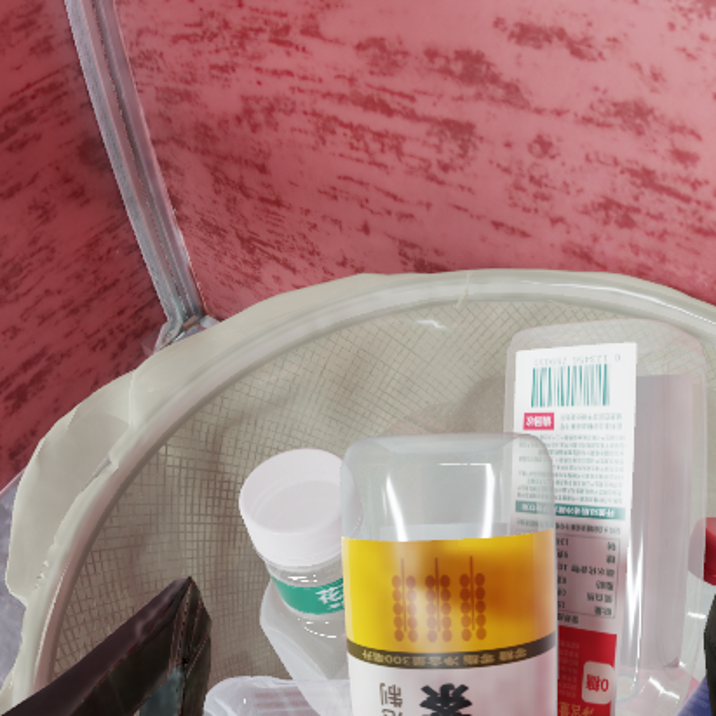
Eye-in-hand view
the plastic bottle seen at 443,558 range from camera	13.3 cm
proximity winner the surface at 455,220 vs the surface at 39,364	the surface at 455,220
the surface at 366,628 or the surface at 112,251 farther away	the surface at 112,251
additional distance the surface at 122,145 beyond the surface at 641,206	28.2 cm
depth to the surface at 601,460	15.9 cm
